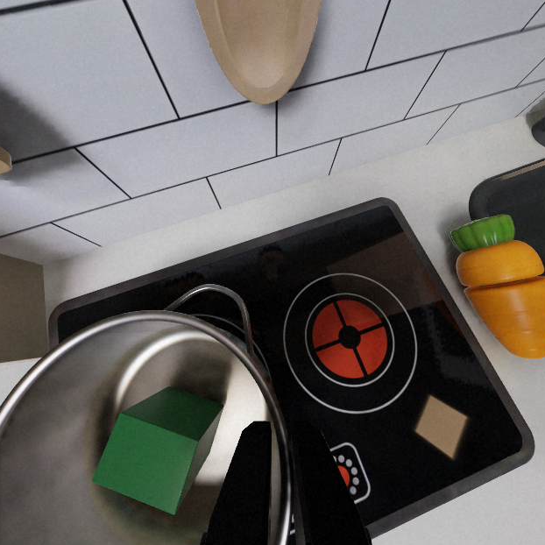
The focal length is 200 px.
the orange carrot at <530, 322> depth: 10.8 centimeters
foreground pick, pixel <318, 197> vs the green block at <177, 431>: The green block at <177, 431>
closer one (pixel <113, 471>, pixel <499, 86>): Pixel <113, 471>
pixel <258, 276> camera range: 14.5 centimeters
